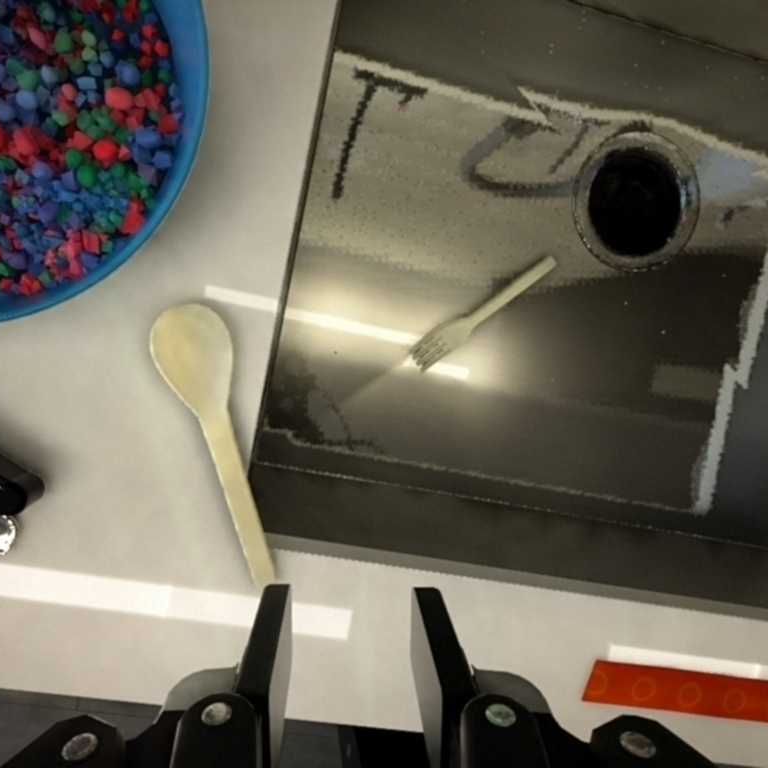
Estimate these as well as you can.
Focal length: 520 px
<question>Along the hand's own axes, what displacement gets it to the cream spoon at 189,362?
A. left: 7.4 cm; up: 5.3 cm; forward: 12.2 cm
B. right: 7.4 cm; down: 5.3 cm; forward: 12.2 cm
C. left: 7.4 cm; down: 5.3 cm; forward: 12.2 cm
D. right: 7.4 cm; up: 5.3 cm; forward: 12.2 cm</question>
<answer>A</answer>
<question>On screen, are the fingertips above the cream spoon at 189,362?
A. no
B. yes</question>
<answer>A</answer>
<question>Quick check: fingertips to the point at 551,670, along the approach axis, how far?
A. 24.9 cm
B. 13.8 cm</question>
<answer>B</answer>
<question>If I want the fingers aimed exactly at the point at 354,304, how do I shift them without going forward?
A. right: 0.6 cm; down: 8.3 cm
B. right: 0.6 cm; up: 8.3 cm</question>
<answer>B</answer>
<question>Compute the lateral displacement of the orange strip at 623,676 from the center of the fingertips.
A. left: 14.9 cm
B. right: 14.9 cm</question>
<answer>B</answer>
